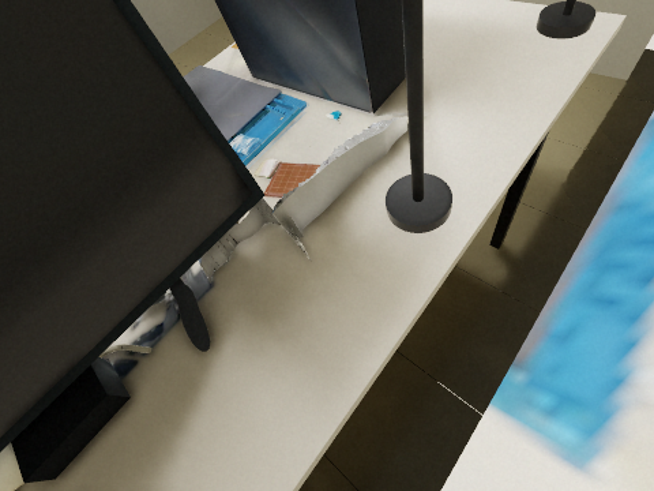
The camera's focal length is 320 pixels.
From the camera, how far is the spot at x=130, y=53? Reply in plain English.
=> Around 27.6 centimetres.
how far behind the small black box at x=75, y=413, depth-wise, is the blue silicone mat at x=267, y=124? Reply in plain English.
=> It's 23.8 centimetres farther away.
Along the viewing direction, how far away is the spot at x=342, y=160? Reply in plain English.
=> 44.5 centimetres from the camera.
I'd like the distance from the camera to the spot at x=620, y=135. Reply in plain English.
=> The spot at x=620, y=135 sits about 128.2 centimetres away.
Looking at this photo, is the spot at x=40, y=124 farther from the camera than the spot at x=506, y=262?
=> no
